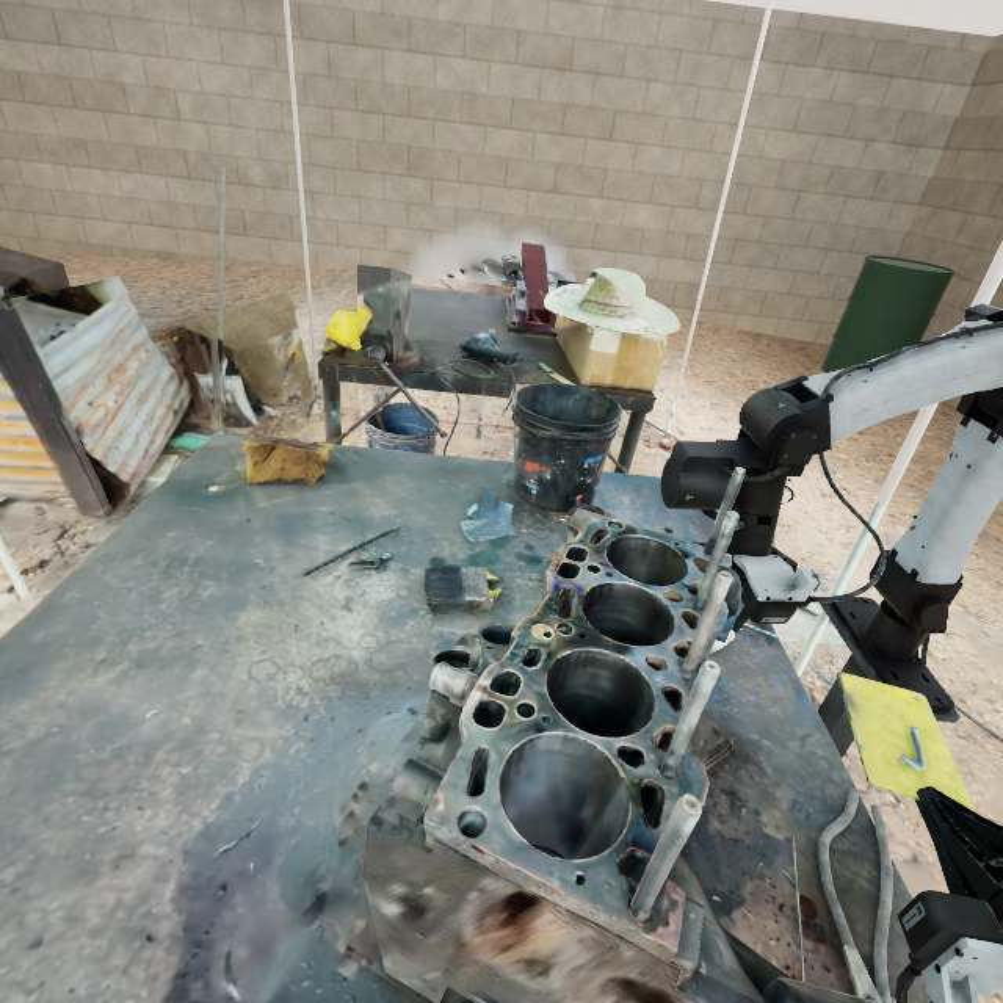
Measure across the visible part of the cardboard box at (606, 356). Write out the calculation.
True size ≈ 15.1 cm
Edge pixels: (601, 385), (611, 331)
Apparent size = √((611 − 601)² + (385 − 331)²) = 55 px
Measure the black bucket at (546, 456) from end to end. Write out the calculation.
True size ≈ 24.5 cm
Edge pixels: (566, 384), (566, 513)
Apparent size = 513 − 384 = 129 px
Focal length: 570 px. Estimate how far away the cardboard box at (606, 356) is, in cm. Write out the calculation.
Depth = focal length × true size / apparent size = 570 × 15.1 / 55 = 156.5 cm
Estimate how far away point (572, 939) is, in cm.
30.3
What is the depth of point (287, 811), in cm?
54.5
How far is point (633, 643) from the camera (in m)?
0.526
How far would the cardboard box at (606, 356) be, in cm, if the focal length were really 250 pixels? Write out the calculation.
Depth = focal length × true size / apparent size = 250 × 15.1 / 55 = 68.6 cm
